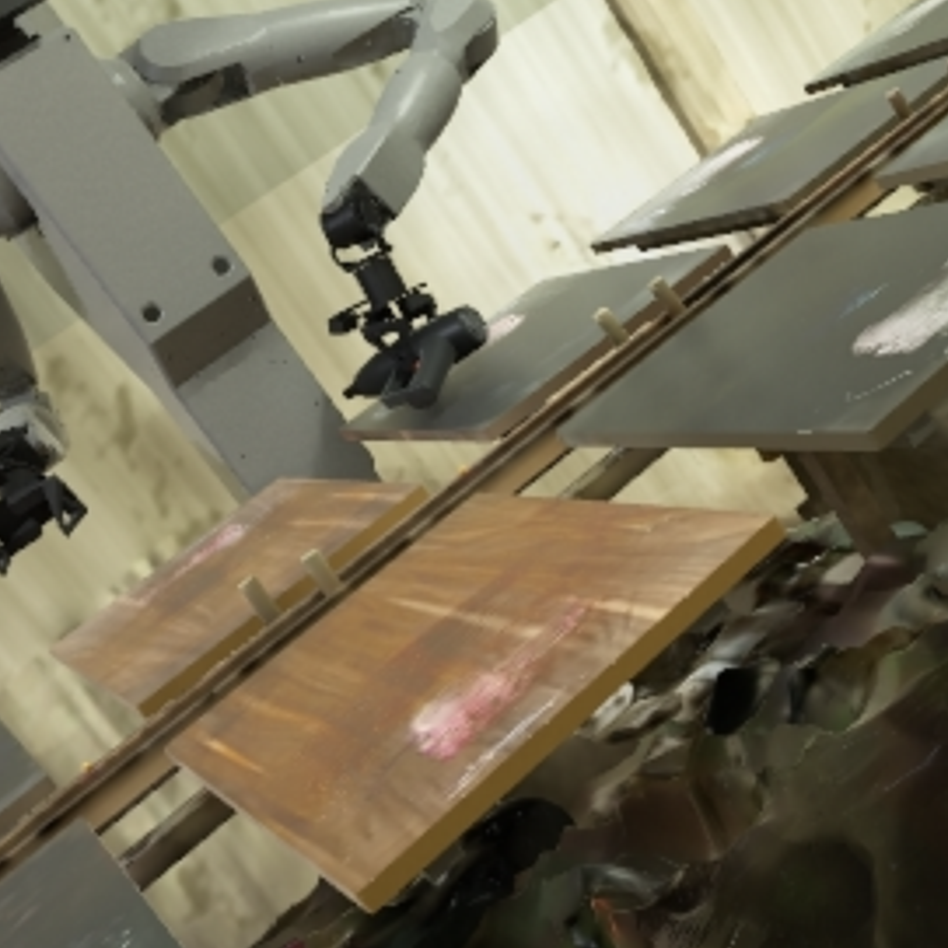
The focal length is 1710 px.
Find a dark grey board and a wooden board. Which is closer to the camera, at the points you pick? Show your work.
Dark grey board: at (827, 334), depth ≈ 161.8 cm
Wooden board: at (480, 690), depth ≈ 131.7 cm
Compare the depths: 131.7 < 161.8
Closer: wooden board
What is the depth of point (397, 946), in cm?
187.6
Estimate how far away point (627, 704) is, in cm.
208.7
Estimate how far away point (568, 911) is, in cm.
179.9
